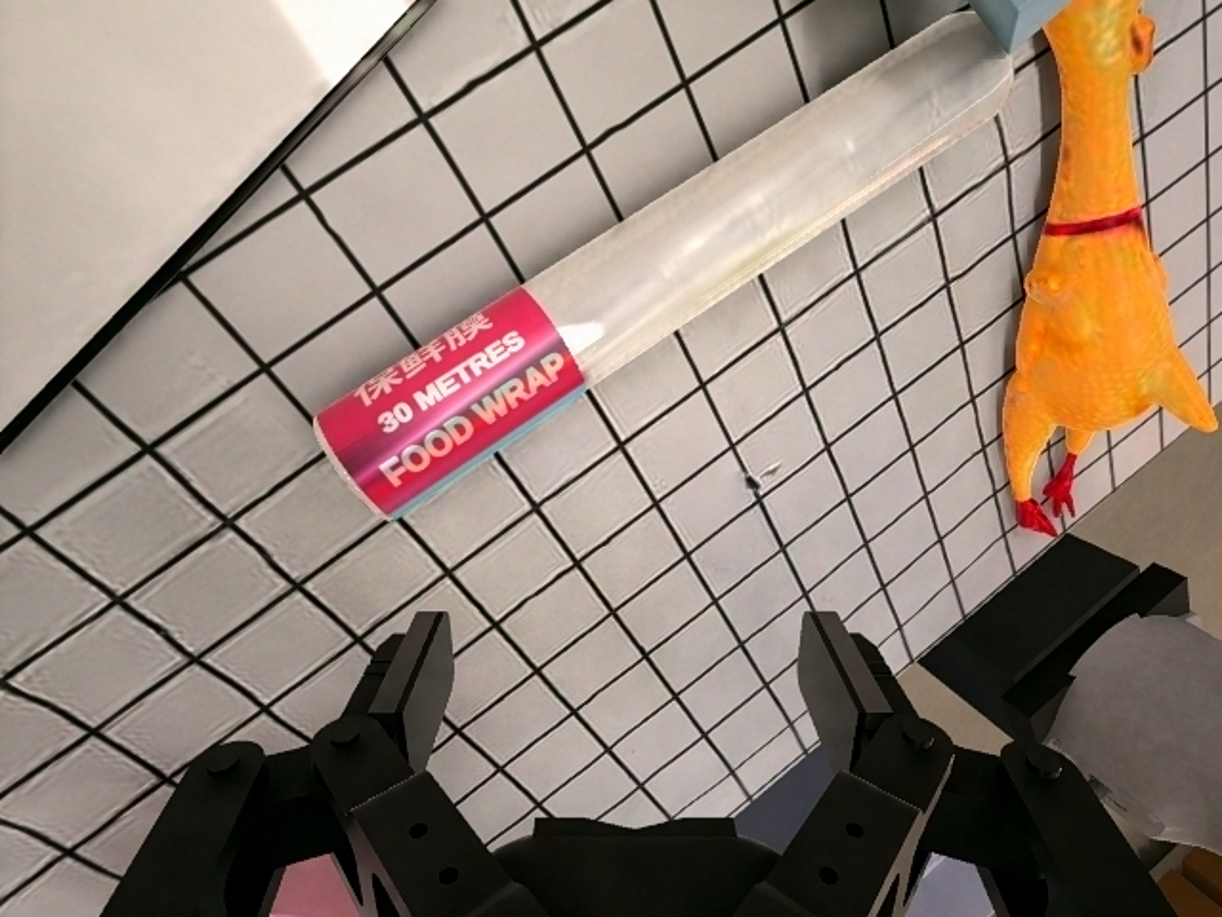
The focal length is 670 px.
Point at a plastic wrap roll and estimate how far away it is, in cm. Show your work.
Position in the image: (726, 213)
Edges: (641, 210), (704, 310)
Apparent size = √((704 - 641)² + (310 - 210)²) = 118 px
True size ≈ 4.4 cm
Distance = focal length × true size / apparent size = 670 × 4.4 / 118 = 25.0 cm
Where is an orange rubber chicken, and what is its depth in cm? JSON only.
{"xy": [1077, 365], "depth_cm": 35.0}
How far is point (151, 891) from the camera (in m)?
0.091
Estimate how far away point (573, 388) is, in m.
0.245
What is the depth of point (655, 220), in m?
0.242
